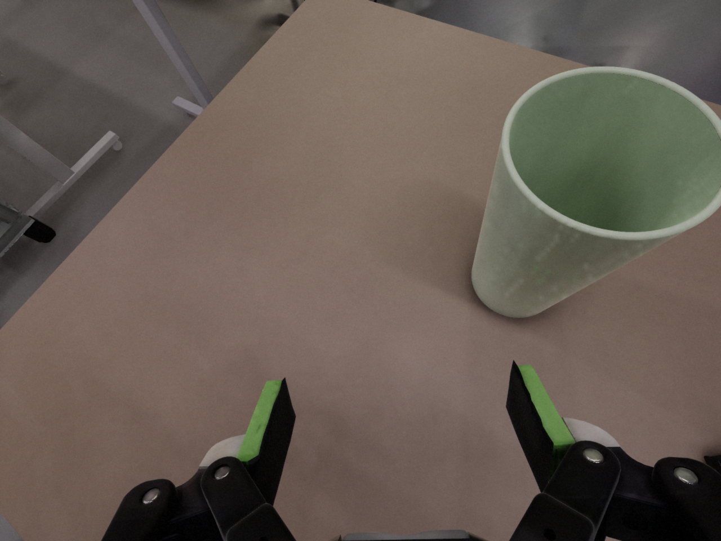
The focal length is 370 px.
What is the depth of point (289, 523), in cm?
25.5
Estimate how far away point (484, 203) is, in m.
0.328
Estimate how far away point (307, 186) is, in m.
0.358
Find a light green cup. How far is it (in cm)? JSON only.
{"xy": [561, 217], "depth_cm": 14.4}
